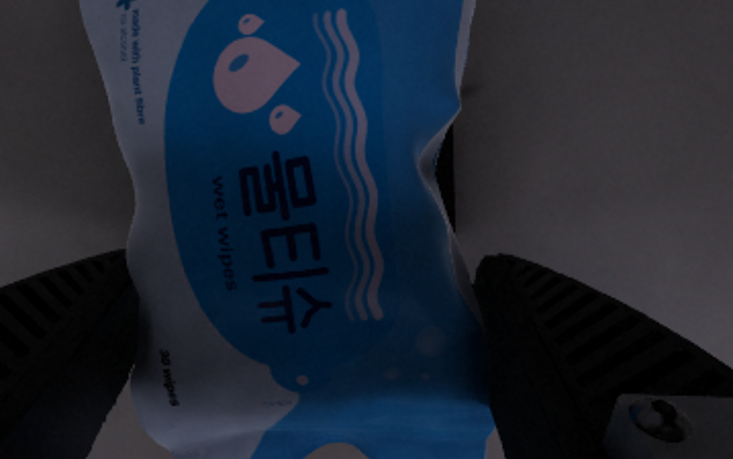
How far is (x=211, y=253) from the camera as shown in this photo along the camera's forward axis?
9.1 centimetres

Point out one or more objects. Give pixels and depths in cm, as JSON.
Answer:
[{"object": "wet wipes pack", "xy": [321, 280], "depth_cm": 9.0}]

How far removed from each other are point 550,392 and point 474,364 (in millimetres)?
23

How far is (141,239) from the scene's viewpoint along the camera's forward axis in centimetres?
9.9

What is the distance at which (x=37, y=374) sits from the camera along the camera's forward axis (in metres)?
0.080

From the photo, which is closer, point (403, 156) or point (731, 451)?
point (731, 451)

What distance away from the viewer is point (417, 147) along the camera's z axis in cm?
9.7

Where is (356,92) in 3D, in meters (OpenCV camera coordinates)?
(-0.002, -0.024, 0.088)

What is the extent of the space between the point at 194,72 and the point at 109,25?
24 mm

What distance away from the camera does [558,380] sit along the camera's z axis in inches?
3.33

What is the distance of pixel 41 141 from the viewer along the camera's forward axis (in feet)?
0.514

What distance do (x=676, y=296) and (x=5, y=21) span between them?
234mm

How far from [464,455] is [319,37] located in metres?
0.098

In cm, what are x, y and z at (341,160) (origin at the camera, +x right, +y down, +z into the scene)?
(-0.5, -1.2, 8.8)

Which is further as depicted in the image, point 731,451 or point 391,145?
point 391,145

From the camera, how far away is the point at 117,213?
0.161 m

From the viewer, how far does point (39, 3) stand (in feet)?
0.493
